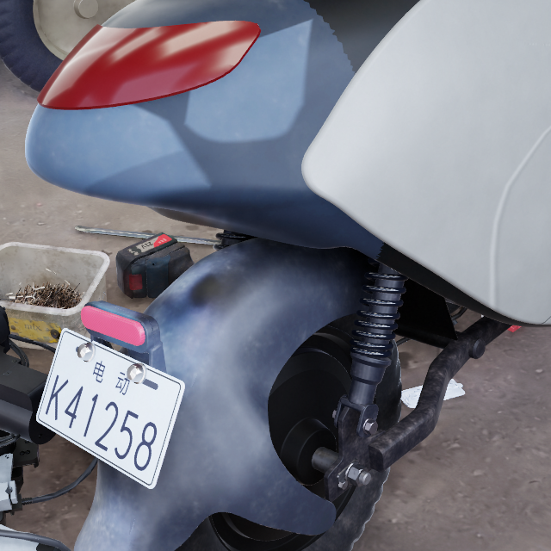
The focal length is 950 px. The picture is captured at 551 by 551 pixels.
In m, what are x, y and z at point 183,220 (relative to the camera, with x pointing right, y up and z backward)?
(-0.093, 0.055, -0.959)

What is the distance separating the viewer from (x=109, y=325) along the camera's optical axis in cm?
81.2

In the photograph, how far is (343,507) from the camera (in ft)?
3.490

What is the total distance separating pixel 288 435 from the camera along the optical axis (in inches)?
37.51

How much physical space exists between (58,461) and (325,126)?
0.693 metres

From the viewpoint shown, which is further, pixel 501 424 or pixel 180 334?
pixel 501 424

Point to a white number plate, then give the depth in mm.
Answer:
(95,386), 838 mm

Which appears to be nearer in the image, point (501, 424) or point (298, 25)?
point (298, 25)

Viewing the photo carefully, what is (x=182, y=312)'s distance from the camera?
848 mm

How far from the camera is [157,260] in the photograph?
5.116ft

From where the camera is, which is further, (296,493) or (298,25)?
(296,493)

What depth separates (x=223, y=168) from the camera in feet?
2.417

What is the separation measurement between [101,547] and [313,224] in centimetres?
34.3

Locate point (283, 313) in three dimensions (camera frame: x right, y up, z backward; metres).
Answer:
(0.008, -0.035, -0.874)

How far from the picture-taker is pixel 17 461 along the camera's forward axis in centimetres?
105.2

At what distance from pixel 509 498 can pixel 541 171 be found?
456 mm

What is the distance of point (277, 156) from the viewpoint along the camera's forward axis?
0.749 metres

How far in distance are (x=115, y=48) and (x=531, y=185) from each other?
0.441 meters
